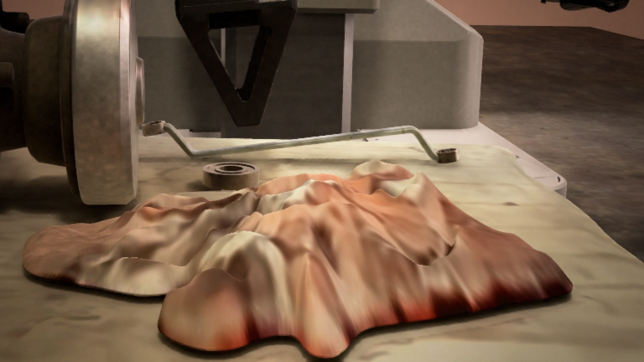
range to the orange rag at pixel (x=275, y=247) = 418 mm
depth of pixel (x=109, y=138) = 518 mm
the long silver wrench at pixel (x=441, y=157) observed depth = 701 mm
